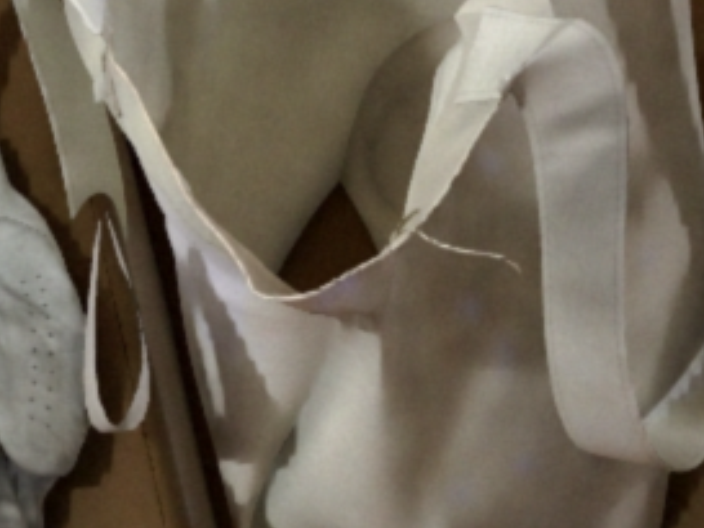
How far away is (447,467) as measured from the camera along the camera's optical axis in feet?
2.545

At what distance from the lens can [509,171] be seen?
2.476ft

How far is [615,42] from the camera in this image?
2.516 ft

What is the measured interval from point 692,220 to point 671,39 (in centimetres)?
7.6

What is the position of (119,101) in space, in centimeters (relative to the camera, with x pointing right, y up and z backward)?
(-6.8, 4.8, -70.2)

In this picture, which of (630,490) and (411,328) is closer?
(411,328)

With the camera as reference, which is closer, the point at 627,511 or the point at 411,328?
the point at 411,328

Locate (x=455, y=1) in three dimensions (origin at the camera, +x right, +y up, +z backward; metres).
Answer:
(0.045, 0.115, -1.049)

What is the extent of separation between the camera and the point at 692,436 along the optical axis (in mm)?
843

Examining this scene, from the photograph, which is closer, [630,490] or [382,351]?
[382,351]

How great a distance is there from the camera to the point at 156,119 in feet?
2.921

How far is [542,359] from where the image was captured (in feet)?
2.592

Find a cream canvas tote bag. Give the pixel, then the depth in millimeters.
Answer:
(390,415), 729 millimeters

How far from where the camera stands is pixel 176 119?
0.915 m

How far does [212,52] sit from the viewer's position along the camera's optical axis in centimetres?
93.0

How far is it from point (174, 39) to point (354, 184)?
0.169 m

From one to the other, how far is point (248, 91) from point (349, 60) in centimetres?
7.1

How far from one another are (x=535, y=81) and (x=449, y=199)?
0.243 feet
